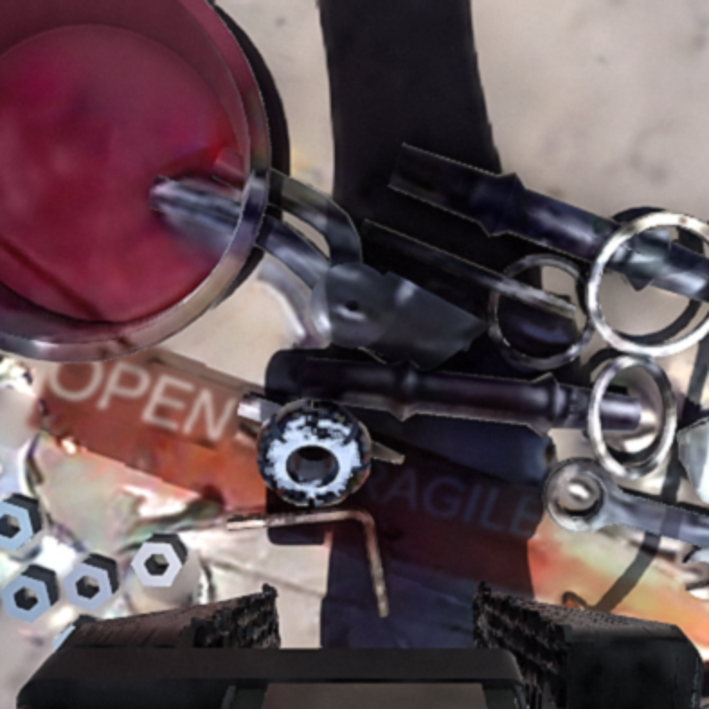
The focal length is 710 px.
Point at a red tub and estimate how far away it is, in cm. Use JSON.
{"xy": [67, 153], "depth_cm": 24.1}
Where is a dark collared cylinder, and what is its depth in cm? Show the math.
Position in the image: (430, 173)
Edge pixels: (399, 154), (599, 251)
Span in pixels = √((599 - 399)² + (251 - 154)²) = 222 px
True span ≈ 7.4 cm
Depth = focal length × true span / span in pixels = 710 × 7.4 / 222 = 23.7 cm
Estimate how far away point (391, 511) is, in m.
0.264
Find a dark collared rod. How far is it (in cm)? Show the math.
Position in the image: (461, 398)
Edge pixels: (302, 380), (586, 408)
Span in pixels = √((586 - 302)² + (408 - 380)²) = 285 px
True span ≈ 9.7 cm
Depth = focal length × true span / span in pixels = 710 × 9.7 / 285 = 24.2 cm
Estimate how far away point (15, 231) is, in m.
0.244
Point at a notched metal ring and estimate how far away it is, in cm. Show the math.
Position in the image: (285, 465)
Edge pixels: (255, 452), (370, 452)
Span in pixels = 370 - 255 = 115 px
True span ≈ 3.8 cm
Depth = focal length × true span / span in pixels = 710 × 3.8 / 115 = 23.5 cm
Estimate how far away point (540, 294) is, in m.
0.245
